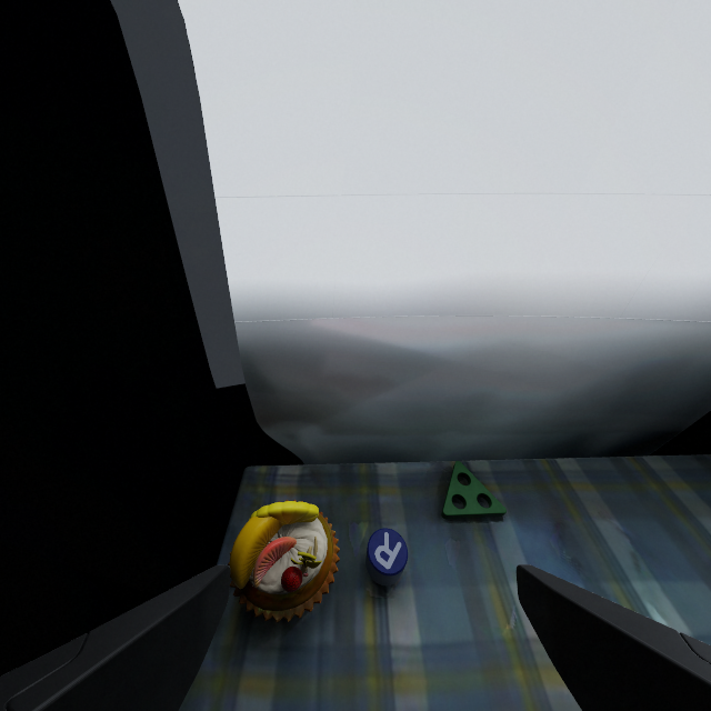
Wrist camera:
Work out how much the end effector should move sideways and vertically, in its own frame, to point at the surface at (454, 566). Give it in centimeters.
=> right by 7.0 cm; down by 7.1 cm
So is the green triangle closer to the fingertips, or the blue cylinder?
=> the blue cylinder
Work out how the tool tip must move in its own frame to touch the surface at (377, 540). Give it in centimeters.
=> right by 1.0 cm; down by 4.5 cm; forward by 11.8 cm
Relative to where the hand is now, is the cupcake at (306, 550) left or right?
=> left
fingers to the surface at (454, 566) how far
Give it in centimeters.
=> about 16.8 cm
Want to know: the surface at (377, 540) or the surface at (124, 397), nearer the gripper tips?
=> the surface at (377, 540)
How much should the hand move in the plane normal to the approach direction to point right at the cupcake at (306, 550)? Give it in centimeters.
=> left by 3.6 cm; down by 3.8 cm
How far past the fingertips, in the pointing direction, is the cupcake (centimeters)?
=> about 9.2 cm
